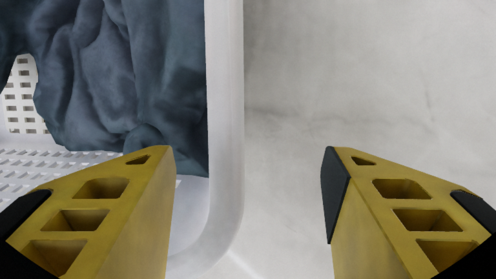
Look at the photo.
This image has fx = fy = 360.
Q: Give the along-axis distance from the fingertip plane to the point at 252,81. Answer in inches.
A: 4.5 in
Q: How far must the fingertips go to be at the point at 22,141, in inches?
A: 9.5 in
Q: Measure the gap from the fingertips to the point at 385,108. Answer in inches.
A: 5.1 in
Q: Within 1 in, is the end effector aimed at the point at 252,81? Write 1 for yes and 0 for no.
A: 0
